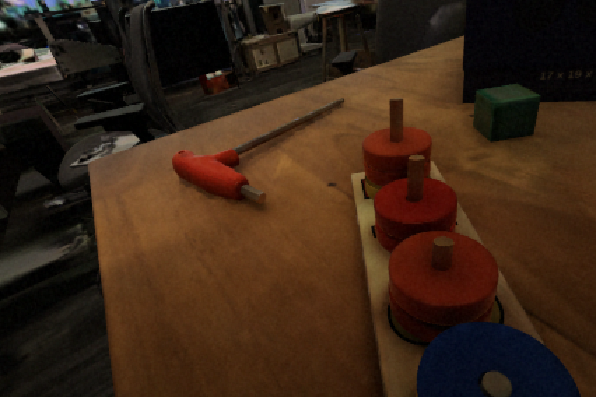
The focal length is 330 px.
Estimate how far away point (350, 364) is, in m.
0.125
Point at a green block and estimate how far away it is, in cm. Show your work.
Location: (518, 115)
Endpoints: (503, 86), (511, 138)
Size in pixels = √((511 − 503)² + (138 − 86)²) = 53 px
Physical size ≈ 4.0 cm
Distance from the camera = focal length × physical size / size in pixels = 330 × 4.0 / 53 = 24.9 cm
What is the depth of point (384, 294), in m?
0.133
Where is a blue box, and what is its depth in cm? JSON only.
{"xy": [514, 6], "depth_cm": 26.4}
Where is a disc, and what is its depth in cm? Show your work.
Location: (460, 304)
Endpoints: (387, 268), (496, 286)
Size in pixels = √((496 − 387)² + (286 − 268)²) = 110 px
Physical size ≈ 3.5 cm
Distance from the camera = focal length × physical size / size in pixels = 330 × 3.5 / 110 = 10.5 cm
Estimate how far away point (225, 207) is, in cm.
22.7
